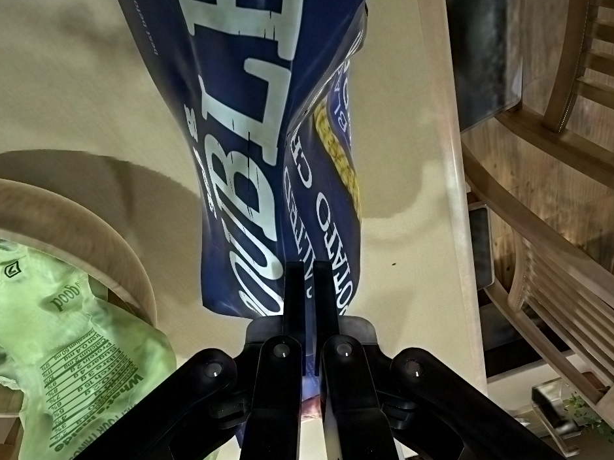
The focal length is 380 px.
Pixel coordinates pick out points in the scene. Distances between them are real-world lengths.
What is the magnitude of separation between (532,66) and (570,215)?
0.807m

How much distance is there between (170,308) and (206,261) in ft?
0.964

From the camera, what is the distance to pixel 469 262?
55.3cm

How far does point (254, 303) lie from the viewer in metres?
0.215

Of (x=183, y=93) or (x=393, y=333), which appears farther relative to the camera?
(x=393, y=333)

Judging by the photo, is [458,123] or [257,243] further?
[458,123]

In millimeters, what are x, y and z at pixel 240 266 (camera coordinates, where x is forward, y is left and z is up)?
(200, 35, -19)

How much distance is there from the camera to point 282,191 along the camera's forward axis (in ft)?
0.438

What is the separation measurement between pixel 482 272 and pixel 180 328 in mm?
891

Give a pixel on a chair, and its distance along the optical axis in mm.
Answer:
(543, 248), 770 mm

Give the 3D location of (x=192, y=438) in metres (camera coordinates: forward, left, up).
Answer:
(0.108, 0.033, -0.060)

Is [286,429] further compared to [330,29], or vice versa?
[330,29]

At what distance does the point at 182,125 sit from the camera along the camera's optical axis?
181mm

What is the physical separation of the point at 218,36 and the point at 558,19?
1.385m

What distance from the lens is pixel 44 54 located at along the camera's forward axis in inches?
11.68

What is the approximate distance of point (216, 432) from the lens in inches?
4.30

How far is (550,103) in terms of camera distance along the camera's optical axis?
2.348 feet

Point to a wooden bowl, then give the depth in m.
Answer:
[60,221], 0.282 m

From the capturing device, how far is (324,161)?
20.6cm
